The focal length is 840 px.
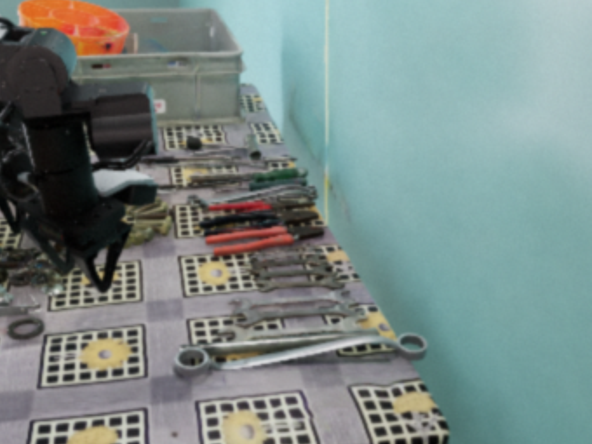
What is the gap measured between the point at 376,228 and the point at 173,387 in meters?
0.554

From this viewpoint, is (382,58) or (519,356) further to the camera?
(382,58)

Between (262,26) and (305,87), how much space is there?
0.471 metres

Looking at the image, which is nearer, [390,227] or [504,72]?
[504,72]

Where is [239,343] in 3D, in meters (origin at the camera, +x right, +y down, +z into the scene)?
(-0.074, 0.157, 1.101)

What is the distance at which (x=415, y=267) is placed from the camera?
1.313 meters

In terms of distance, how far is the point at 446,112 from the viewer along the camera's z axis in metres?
1.150

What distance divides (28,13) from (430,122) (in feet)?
3.354

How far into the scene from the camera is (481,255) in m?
1.087

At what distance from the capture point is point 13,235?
4.475 feet

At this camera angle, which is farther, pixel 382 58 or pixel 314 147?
pixel 314 147

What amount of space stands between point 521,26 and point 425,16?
27.1 cm

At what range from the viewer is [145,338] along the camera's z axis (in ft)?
3.708

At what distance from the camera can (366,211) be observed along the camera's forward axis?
4.985 ft

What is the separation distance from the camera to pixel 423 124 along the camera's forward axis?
4.034 feet

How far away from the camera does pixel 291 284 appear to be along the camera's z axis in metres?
1.262

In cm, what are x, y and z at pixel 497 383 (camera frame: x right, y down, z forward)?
(25.1, 20.1, 107.9)
